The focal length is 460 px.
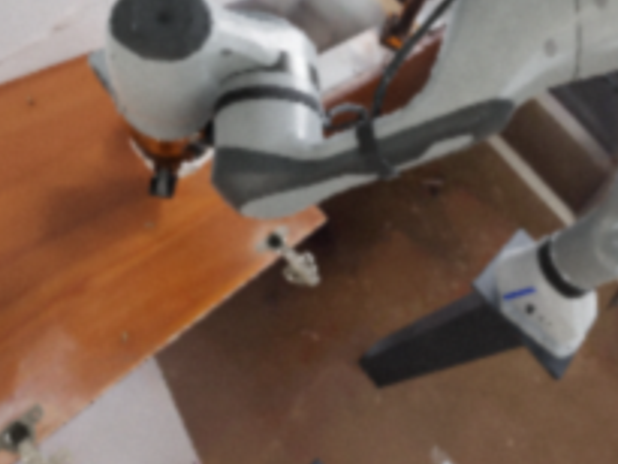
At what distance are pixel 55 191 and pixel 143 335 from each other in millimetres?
250

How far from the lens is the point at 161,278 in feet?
2.297

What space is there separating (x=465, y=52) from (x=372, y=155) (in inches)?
3.93

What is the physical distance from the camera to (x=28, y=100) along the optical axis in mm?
765

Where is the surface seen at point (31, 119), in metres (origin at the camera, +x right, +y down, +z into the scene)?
(-0.406, -0.178, 0.754)

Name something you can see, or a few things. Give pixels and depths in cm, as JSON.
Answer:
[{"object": "silver cabinet hinge", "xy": [22, 441], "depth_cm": 59.5}, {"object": "orange-brown wooden board", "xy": [46, 269], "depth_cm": 67.2}]

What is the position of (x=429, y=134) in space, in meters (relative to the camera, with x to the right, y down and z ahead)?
(0.095, -0.075, 0.328)

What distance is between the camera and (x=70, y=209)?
71.2 cm

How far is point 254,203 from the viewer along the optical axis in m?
0.386

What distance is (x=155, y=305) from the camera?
2.242 feet

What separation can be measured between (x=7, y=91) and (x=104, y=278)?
0.342 metres

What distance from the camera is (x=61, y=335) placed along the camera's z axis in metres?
0.644

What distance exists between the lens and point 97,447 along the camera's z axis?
0.987m

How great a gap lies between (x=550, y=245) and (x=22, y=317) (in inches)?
31.09

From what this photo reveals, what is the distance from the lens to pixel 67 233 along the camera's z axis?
69.7 cm

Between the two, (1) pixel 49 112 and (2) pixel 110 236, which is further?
(1) pixel 49 112
